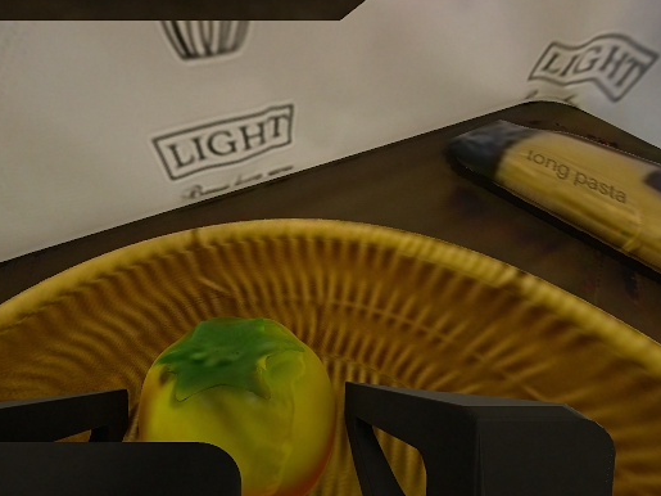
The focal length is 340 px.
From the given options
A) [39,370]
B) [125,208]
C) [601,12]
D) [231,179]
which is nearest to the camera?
[39,370]

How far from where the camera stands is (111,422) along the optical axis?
0.098 metres

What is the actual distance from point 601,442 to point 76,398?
0.362 ft

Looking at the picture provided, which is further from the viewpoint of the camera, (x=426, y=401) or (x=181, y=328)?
(x=181, y=328)

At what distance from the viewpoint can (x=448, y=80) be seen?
0.894 feet

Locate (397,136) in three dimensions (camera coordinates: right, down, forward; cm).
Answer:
(5.0, -8.9, 29.6)

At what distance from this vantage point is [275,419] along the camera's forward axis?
9.2 centimetres

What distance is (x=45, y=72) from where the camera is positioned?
0.456ft

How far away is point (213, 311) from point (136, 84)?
123mm

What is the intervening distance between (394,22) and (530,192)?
0.131 metres

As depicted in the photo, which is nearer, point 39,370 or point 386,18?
point 39,370

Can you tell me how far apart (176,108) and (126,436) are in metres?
0.169

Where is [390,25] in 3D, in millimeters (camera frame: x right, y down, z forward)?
(33, -133, 220)

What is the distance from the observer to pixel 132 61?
0.155 m

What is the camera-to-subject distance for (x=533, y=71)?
11.70 inches

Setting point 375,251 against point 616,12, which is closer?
point 375,251

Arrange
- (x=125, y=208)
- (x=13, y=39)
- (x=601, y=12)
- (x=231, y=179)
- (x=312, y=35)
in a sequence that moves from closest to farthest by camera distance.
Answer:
(x=13, y=39)
(x=312, y=35)
(x=125, y=208)
(x=231, y=179)
(x=601, y=12)

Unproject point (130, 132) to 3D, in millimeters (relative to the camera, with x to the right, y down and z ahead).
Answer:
(-115, -65, 181)

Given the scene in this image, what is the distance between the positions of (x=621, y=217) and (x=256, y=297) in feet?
0.664

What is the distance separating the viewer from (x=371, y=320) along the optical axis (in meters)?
0.149

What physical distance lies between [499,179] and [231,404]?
0.219 meters

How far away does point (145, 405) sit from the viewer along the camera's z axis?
0.097 metres

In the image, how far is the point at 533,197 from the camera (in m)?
0.234
